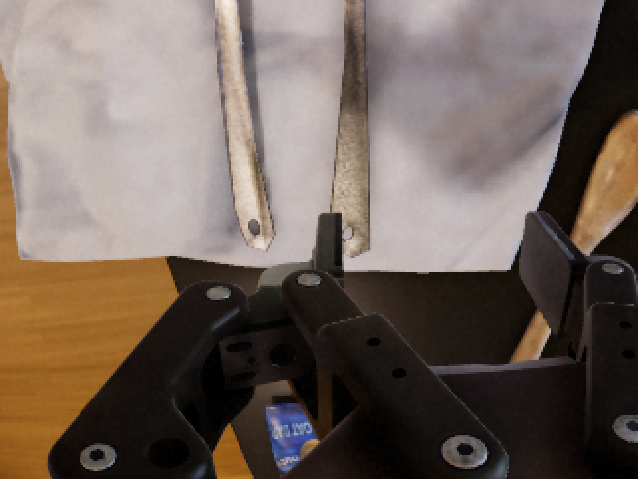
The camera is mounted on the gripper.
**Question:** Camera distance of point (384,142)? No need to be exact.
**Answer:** Roughly 29 centimetres

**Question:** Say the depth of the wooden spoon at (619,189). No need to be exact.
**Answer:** Roughly 31 centimetres

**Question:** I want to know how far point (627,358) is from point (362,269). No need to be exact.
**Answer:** Roughly 24 centimetres

